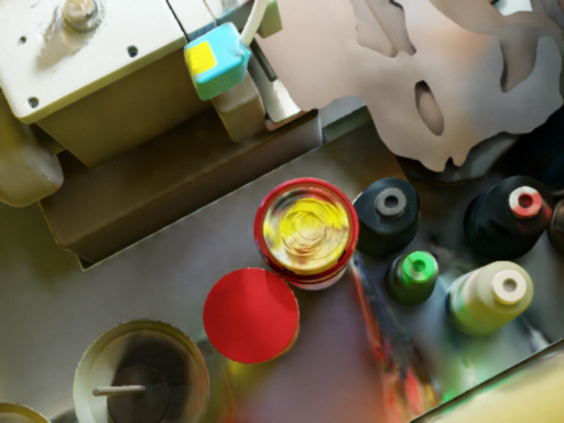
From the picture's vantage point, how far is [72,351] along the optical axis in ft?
2.045

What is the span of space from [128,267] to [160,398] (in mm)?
151

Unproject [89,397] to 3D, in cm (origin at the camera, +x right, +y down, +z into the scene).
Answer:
(-13.9, 13.4, 52.9)

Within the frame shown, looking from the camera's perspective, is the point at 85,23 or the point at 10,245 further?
the point at 10,245

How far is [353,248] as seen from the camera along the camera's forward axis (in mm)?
507

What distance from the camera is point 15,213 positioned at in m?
0.655

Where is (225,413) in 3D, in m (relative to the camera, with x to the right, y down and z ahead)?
(-0.047, 0.166, 0.601)

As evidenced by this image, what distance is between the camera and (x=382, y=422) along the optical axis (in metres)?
0.589

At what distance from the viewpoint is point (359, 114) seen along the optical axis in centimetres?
64.9

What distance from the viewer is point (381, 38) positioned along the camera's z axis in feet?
1.833

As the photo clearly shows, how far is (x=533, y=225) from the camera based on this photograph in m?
0.520

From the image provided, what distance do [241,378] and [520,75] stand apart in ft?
1.084

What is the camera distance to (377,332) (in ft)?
1.986

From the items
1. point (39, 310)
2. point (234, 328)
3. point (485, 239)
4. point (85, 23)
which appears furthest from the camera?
point (39, 310)

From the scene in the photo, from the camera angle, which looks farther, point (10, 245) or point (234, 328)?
point (10, 245)

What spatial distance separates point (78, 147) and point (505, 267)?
1.038 ft

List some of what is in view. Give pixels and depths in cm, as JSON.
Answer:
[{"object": "green-topped thread cone", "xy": [411, 284], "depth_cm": 52.8}, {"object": "blue gooseneck lamp", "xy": [206, 61], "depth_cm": 45.6}, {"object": "black thread cone", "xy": [497, 234], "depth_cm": 53.8}, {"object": "red cylinder", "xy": [256, 304], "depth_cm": 50.0}, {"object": "pale thread cone", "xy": [465, 304], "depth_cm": 52.4}, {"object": "round red-rimmed container", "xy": [296, 219], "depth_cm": 49.9}]

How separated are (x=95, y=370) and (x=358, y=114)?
0.310 meters
